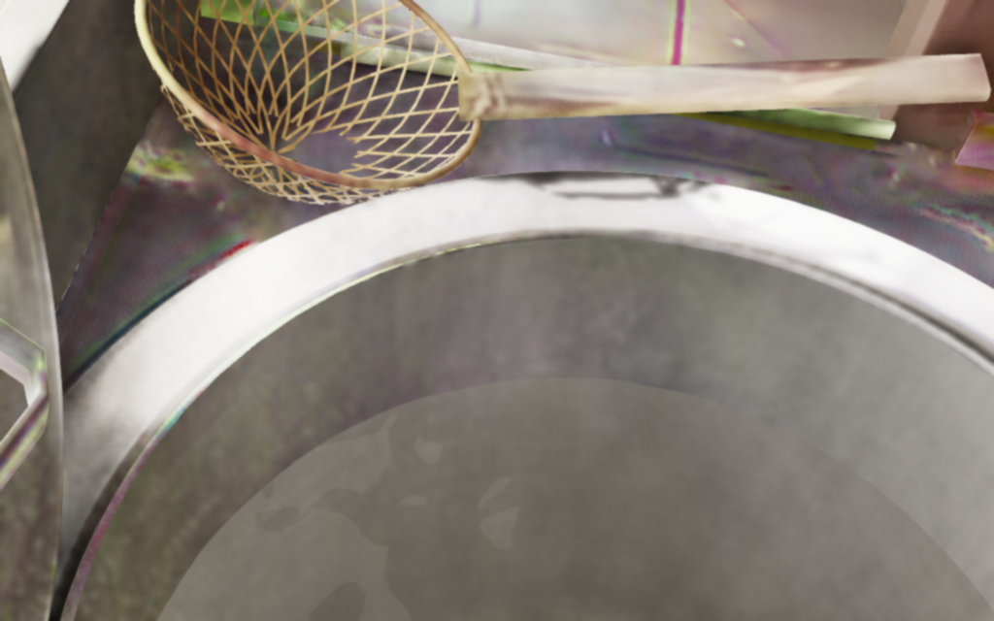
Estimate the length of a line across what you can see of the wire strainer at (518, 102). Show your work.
Actual span ≈ 28.9 cm
Opposite edges: (168, 102), (952, 102)
Span in pixels = 952 - 168 = 784 px
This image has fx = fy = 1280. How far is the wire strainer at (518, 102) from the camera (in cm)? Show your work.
Depth = focal length · actual span / span in pixels = 1280 · 28.9 / 784 = 47.2 cm
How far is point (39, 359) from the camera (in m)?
0.258
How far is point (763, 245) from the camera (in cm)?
48.6
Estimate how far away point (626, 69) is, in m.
0.488
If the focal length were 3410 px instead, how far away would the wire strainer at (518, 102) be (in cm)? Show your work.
Depth = focal length · actual span / span in pixels = 3410 · 28.9 / 784 = 125.7 cm
